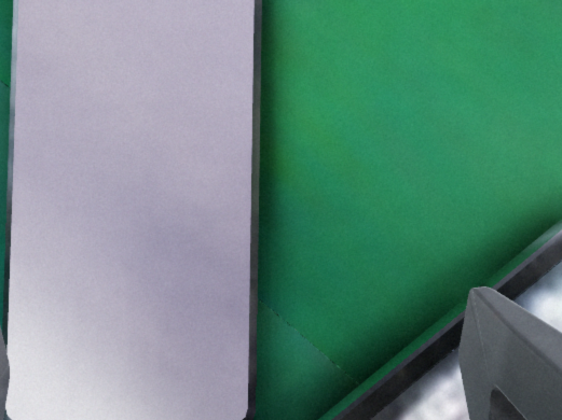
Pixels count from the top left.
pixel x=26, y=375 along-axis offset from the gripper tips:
32mm
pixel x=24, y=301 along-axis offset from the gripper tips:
41mm
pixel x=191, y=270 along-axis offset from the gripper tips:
44mm
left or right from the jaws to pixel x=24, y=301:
left
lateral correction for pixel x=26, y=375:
left
